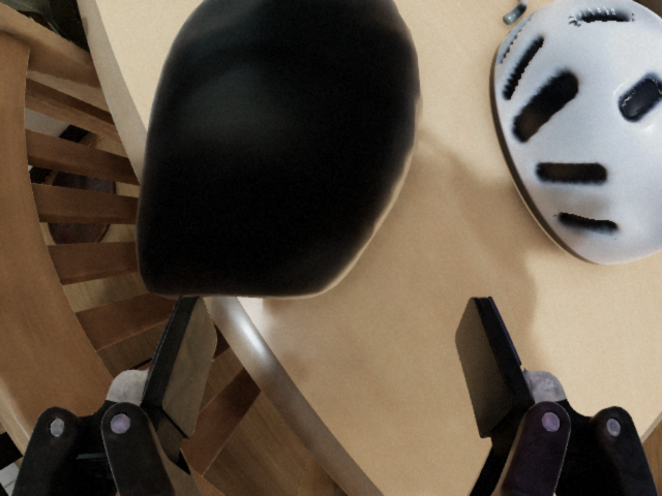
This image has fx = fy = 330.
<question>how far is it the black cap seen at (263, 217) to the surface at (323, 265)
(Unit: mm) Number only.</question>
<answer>29</answer>
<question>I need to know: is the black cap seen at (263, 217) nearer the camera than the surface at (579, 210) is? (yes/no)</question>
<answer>yes</answer>
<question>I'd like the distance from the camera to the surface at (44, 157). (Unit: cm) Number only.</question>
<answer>15.9</answer>
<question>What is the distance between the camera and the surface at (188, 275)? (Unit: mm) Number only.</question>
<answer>103</answer>
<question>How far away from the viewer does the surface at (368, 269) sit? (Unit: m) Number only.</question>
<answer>0.181</answer>
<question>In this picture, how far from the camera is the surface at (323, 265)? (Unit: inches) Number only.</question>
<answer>4.5</answer>
